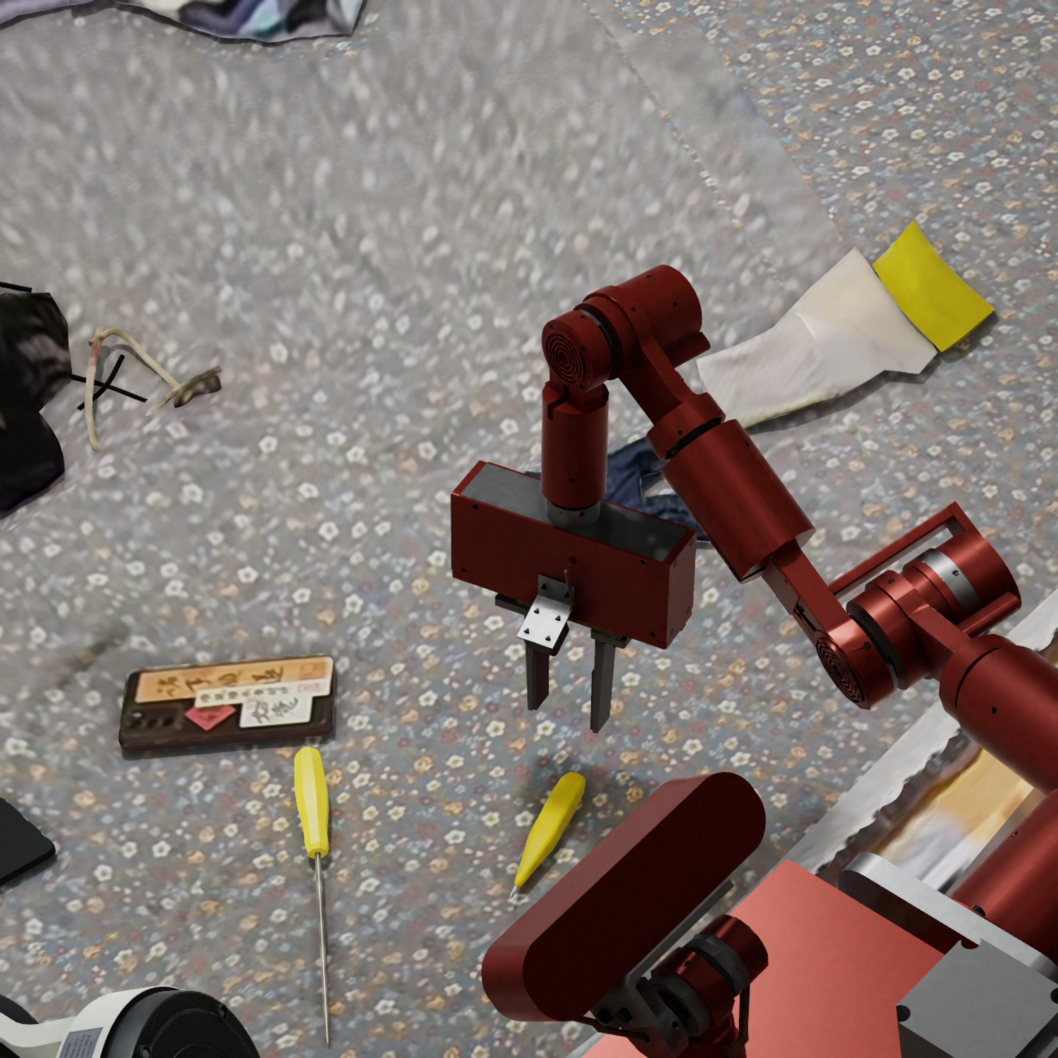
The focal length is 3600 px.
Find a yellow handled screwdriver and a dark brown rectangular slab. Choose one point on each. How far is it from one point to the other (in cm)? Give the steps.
Yellow handled screwdriver: at (317, 840), depth ≈ 250.2 cm
Dark brown rectangular slab: at (195, 713), depth ≈ 260.8 cm
Gap in the image plane ≈ 12.6 cm
Depth gap = 260.8 − 250.2 = 10.6 cm
Total distance = √(gap in the image plane² + depth gap²) = √(12.6² + 10.6²) = 16.5 cm
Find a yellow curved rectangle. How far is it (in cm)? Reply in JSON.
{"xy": [909, 283], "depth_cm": 279.9}
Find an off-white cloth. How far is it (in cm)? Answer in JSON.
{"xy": [860, 344], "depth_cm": 276.8}
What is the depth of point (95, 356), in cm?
285.4
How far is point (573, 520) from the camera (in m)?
2.384
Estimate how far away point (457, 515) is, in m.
2.425
